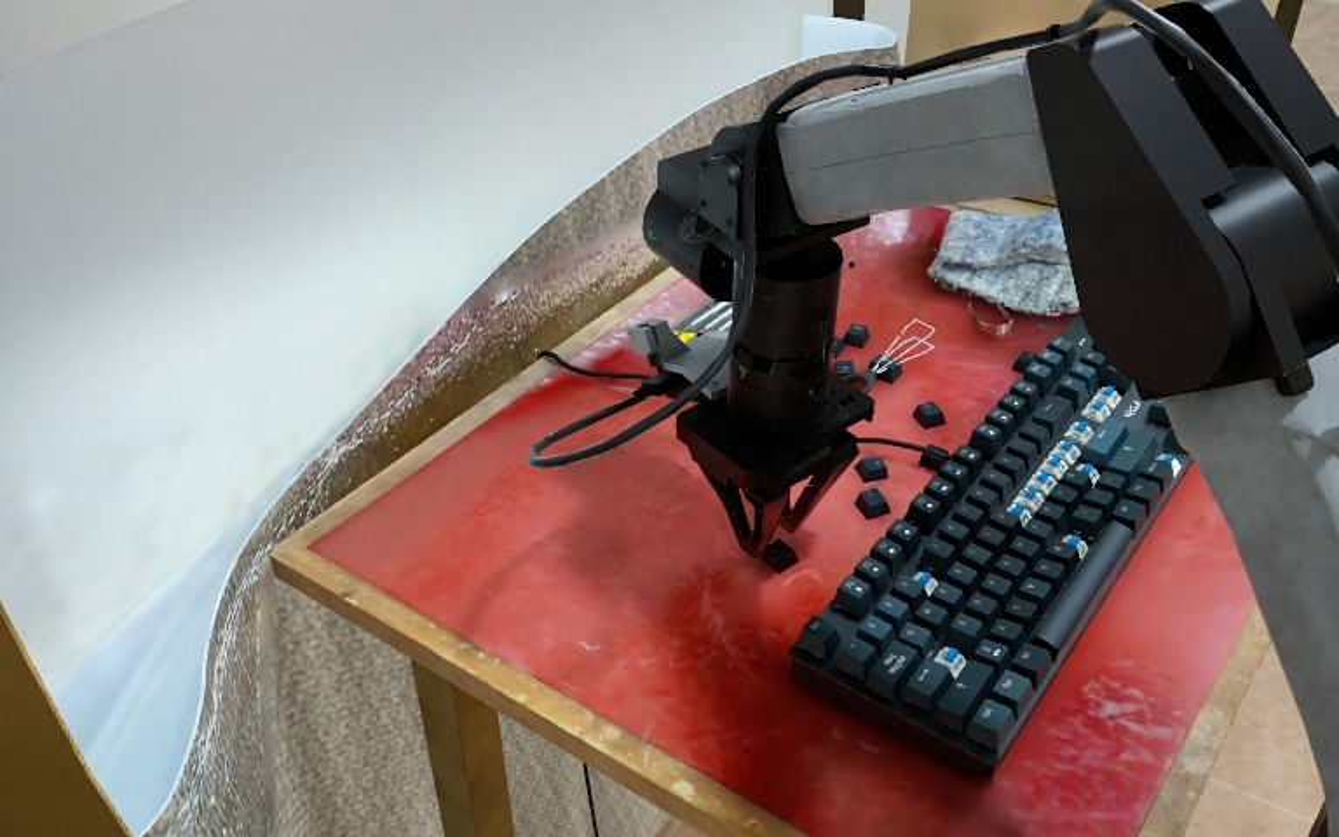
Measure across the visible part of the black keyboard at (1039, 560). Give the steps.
Real size ≈ 12.4 cm
Endpoints: (924, 487), (1103, 602)
Apparent size = √((1103 - 924)² + (602 - 487)²) = 213 px
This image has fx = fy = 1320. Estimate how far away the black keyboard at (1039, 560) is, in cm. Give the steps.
Distance = focal length · real size / apparent size = 1320 · 12.4 / 213 = 76.8 cm
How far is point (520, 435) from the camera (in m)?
0.933
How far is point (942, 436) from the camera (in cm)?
92.5
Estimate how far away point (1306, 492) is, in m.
0.440
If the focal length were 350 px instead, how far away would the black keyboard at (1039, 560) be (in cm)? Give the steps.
Distance = focal length · real size / apparent size = 350 · 12.4 / 213 = 20.4 cm
